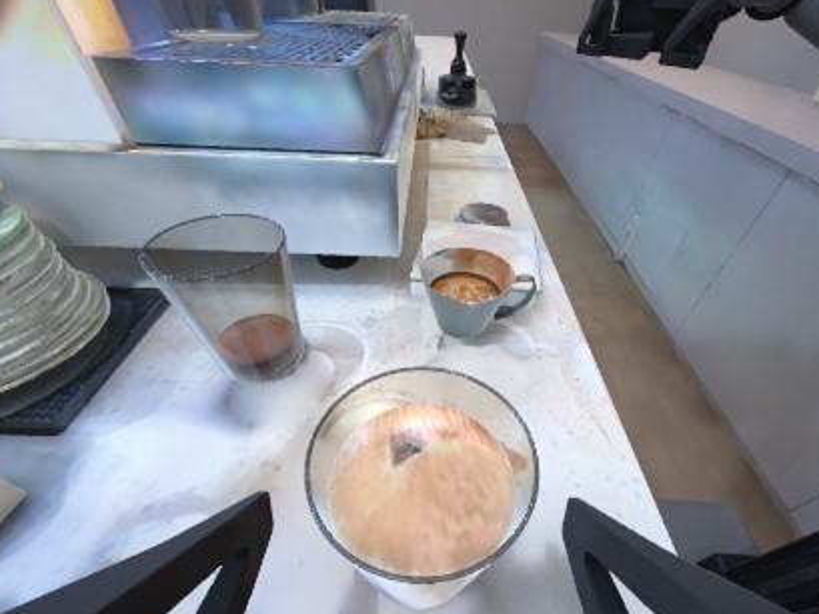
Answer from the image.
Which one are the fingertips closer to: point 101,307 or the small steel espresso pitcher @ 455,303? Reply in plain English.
The small steel espresso pitcher sits closer.
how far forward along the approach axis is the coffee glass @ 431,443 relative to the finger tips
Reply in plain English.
Approx. 0.039 m.
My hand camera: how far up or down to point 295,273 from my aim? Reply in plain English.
Point 295,273 is 0.041 m up.
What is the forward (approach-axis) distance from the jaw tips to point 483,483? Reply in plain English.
Estimated 0.024 m.
